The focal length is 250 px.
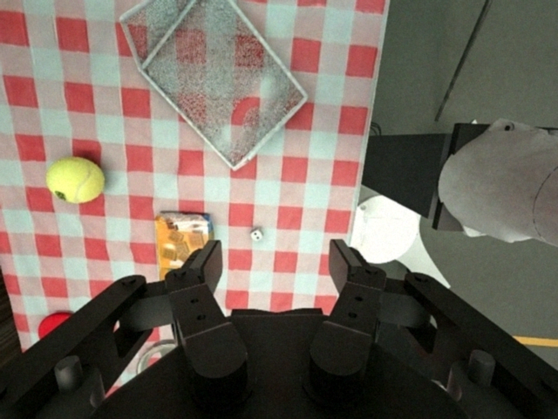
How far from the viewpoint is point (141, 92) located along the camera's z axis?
37.3cm

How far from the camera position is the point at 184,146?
1.295 ft

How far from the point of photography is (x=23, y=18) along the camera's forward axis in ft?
1.136

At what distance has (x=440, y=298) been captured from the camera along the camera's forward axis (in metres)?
0.091

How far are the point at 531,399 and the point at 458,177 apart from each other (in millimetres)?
392

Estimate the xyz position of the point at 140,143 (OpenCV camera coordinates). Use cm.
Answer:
(-21.3, -10.1, 39.2)

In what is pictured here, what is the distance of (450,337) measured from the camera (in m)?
0.080

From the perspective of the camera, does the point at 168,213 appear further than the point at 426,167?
No

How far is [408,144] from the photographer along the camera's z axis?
0.508m

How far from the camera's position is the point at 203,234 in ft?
1.340

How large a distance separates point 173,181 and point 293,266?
24.7 centimetres

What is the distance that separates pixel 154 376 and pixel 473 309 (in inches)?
3.85

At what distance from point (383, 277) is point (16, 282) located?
62.1 cm

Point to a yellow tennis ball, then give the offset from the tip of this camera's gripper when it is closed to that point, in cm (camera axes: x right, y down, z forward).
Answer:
[60,178], offset (-28.8, -6.8, 18.5)

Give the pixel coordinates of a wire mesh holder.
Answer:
[146,3]

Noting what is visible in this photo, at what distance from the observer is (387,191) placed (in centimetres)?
59.1

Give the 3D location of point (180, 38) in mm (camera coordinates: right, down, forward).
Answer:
(-135, -235, 351)

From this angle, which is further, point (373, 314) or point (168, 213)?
point (168, 213)
